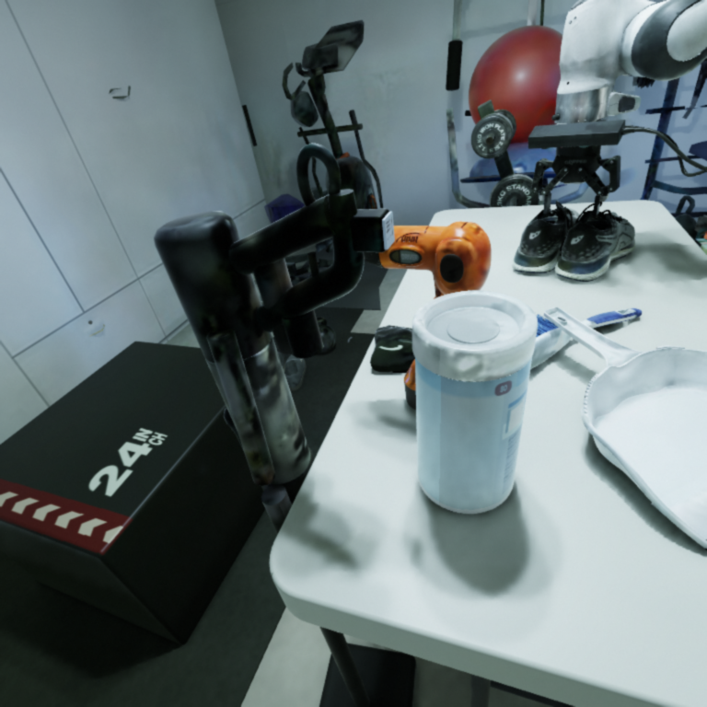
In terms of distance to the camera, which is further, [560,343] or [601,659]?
[560,343]

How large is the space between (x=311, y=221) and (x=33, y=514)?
3.702 ft

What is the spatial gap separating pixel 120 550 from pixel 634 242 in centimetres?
133.9

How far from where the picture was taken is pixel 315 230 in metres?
0.344

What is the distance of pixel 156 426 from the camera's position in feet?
3.980

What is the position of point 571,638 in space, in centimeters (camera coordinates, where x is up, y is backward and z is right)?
(-23.4, -33.8, 17.9)

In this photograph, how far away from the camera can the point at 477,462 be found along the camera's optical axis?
1.293 feet

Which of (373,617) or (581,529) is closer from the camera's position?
(373,617)

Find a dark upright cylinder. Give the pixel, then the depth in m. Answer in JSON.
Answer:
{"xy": [214, 275], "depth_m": 0.405}

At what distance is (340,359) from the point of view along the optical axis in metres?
2.232

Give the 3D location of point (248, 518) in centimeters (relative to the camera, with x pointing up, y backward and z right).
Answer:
(-56.6, -140.9, -36.1)

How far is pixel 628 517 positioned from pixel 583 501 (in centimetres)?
4.1

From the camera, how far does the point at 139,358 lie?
5.081ft

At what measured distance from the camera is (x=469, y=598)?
373mm

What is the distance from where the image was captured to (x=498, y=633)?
34.8 centimetres

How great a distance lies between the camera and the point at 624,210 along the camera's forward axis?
1.100 meters

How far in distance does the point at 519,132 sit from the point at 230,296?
95.54 inches
